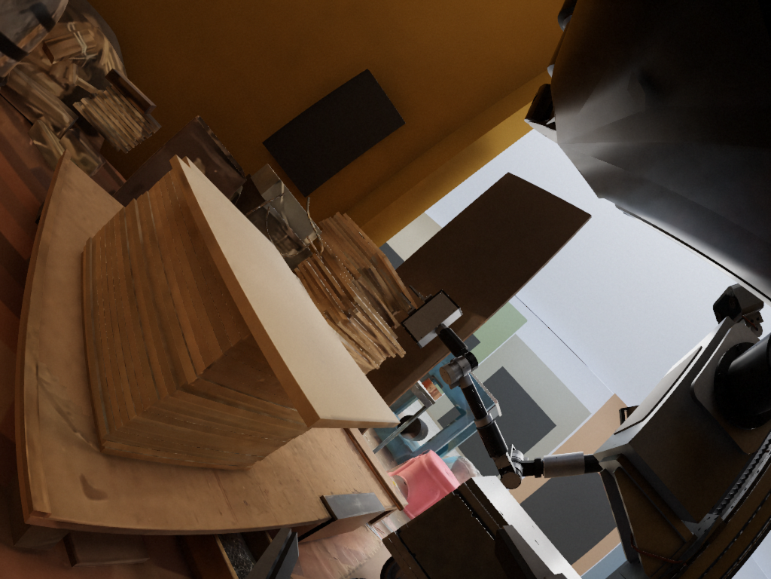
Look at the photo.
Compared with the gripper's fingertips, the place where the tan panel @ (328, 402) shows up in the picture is higher.
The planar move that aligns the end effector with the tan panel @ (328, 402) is 45 millimetres left and 41 millimetres up.
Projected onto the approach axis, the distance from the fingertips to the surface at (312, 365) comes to 154 millimetres.
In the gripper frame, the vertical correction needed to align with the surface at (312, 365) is 65 millimetres up.
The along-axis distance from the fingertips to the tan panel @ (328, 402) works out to 122 millimetres.
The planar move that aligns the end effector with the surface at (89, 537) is 322 millimetres left and 143 millimetres down.
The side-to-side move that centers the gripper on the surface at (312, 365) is 62 millimetres left.
